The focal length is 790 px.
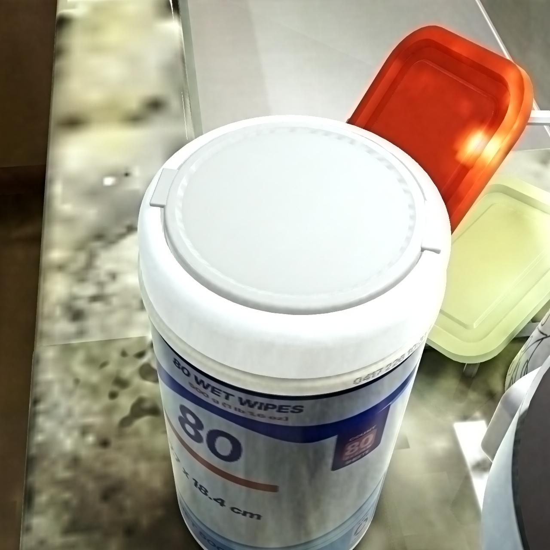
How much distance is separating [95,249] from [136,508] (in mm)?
187

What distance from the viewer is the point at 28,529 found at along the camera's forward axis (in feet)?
1.331

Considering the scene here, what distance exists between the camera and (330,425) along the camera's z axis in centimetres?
27.3

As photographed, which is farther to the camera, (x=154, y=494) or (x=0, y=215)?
(x=0, y=215)

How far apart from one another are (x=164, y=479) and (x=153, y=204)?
211 millimetres

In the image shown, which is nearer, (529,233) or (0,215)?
(529,233)

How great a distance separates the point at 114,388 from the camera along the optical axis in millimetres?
460

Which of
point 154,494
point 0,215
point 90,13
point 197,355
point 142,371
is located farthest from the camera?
point 0,215

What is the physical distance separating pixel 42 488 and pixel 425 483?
8.07 inches

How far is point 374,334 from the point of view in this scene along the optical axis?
0.239m

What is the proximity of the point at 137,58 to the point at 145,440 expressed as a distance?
0.362m

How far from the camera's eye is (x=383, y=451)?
323 mm

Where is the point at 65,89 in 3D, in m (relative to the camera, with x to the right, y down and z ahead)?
(-0.170, -0.150, 0.639)

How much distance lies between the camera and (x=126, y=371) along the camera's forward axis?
46.8 cm

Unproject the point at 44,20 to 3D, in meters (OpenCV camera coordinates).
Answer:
(-0.411, -0.454, 1.409)

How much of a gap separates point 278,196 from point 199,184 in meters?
0.027

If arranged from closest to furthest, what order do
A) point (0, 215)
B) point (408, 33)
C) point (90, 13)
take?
point (90, 13), point (408, 33), point (0, 215)

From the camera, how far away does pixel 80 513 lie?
411 millimetres

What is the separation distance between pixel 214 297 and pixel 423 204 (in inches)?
3.11

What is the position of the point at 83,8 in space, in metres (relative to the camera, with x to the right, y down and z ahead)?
(-0.174, -0.241, 0.715)

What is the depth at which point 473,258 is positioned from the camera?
0.484 m

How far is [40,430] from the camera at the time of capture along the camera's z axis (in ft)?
1.449

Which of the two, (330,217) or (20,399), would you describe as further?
(20,399)
